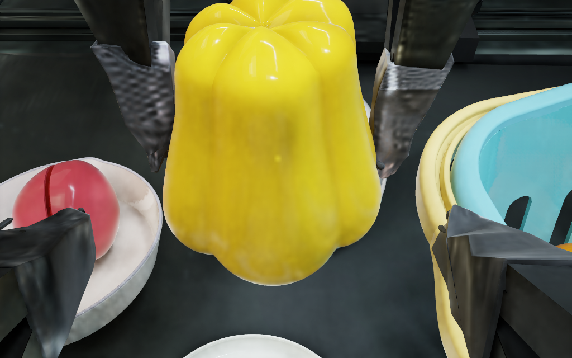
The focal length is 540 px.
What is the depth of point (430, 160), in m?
0.182
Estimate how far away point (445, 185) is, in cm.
17.6
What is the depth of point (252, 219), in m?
0.107
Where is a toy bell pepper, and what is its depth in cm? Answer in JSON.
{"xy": [246, 169], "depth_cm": 10.0}
